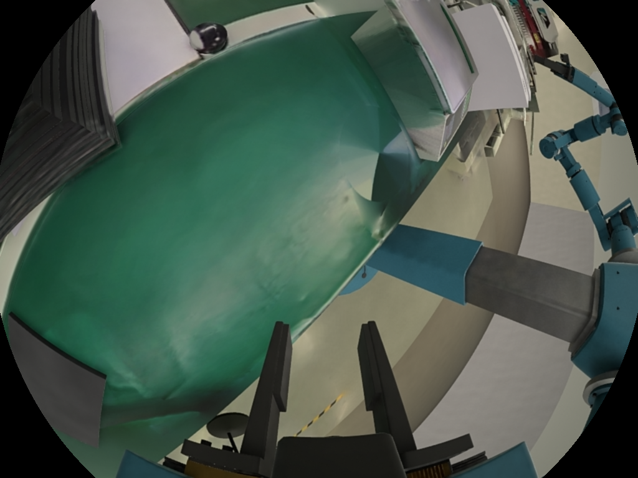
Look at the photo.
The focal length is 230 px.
[request] Which is further off, the point at [318, 404] or the point at [248, 394]?
[reply] point at [318, 404]
[request] Give me the depth of the point at [338, 353]. Measure in m.
[reply] 1.52
[request] Check whether the distance from the camera to the point at [361, 306] exceeds 0.9 m.
[reply] Yes
[request] Tell me: the point at [403, 297] or the point at [250, 417], which is nearer the camera?
[reply] point at [250, 417]
[request] Let me know the depth of the point at [334, 394]. Measure in m.
[reply] 1.63
